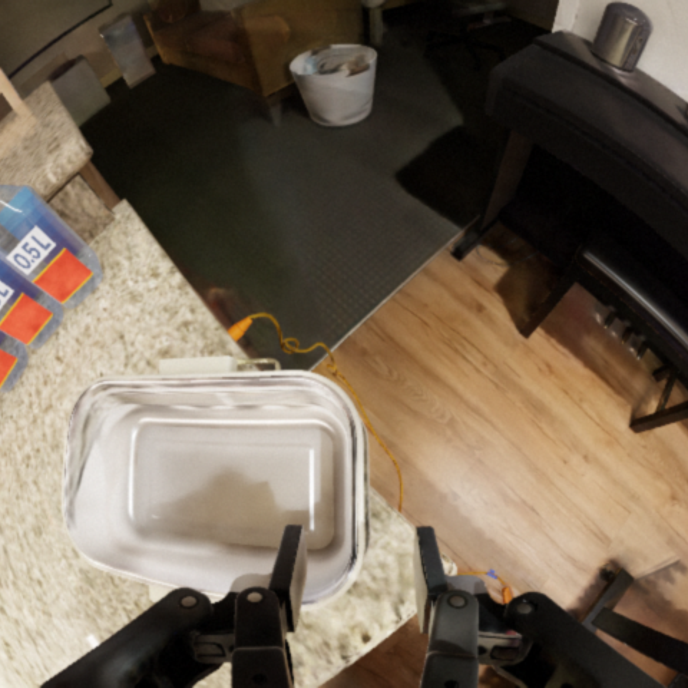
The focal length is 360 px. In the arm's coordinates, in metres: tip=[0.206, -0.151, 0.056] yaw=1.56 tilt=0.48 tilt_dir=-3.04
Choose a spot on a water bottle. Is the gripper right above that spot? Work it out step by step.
Water bottle: at (63, 278)
Where the gripper would land: (363, 535)
Error right in the picture ≈ -0.286 m
Error up in the picture ≈ 0.177 m
Picture right, in the arm's axes = (cos(yaw), sin(yaw)) = (cos(1.56), sin(1.56)) = (0.011, 1.000)
Picture up, in the arm's axes = (-sin(yaw), cos(yaw)) = (-1.000, 0.011)
Move = error right * picture right + error up * picture up = -0.286 * (0.011, 1.000) + 0.177 * (-1.000, 0.011) = (-0.180, -0.284) m
New position = tip + move = (0.206, -0.151) + (-0.180, -0.284) = (0.026, -0.435) m
Length of the move = sqrt((-0.180)^2 + (-0.284)^2) = 0.336 m
Lined up (within 0.02 m)? 0.336 >= 0.02, so no
